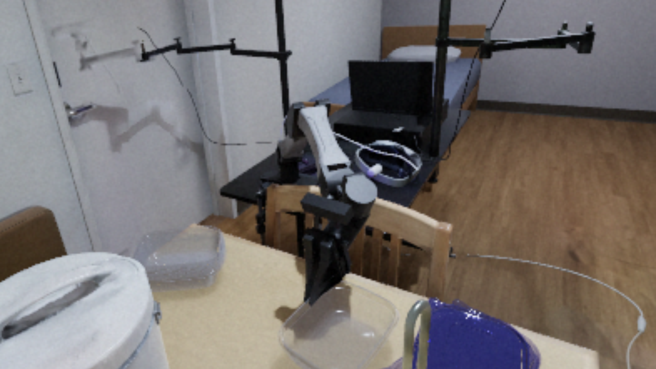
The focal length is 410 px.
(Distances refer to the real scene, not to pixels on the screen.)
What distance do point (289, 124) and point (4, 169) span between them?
107.5 cm

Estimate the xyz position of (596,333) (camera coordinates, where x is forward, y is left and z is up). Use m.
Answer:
(1.919, -1.020, -0.576)

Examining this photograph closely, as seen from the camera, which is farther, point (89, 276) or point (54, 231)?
point (54, 231)

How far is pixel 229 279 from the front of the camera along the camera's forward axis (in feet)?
3.03

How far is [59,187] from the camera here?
1.47m

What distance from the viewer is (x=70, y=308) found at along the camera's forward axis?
50.6 centimetres

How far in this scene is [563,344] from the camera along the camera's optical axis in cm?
81.7

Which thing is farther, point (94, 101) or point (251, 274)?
point (94, 101)

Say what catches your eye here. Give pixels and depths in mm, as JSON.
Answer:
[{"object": "clear plastic container", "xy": [319, 331], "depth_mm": 775}, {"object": "laptop", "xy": [389, 84], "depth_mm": 1755}, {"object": "wooden chair", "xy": [409, 224], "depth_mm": 997}]

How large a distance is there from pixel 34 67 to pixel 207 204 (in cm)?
144.4

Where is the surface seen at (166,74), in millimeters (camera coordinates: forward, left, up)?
(2047, 877, 593)

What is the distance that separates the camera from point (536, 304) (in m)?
2.05

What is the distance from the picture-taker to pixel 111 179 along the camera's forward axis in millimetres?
1857

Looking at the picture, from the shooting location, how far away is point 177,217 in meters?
2.35

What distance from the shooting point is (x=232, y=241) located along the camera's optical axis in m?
1.06

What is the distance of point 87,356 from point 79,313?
0.286 feet

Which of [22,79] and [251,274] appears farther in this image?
[22,79]

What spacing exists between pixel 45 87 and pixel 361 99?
128.6 centimetres
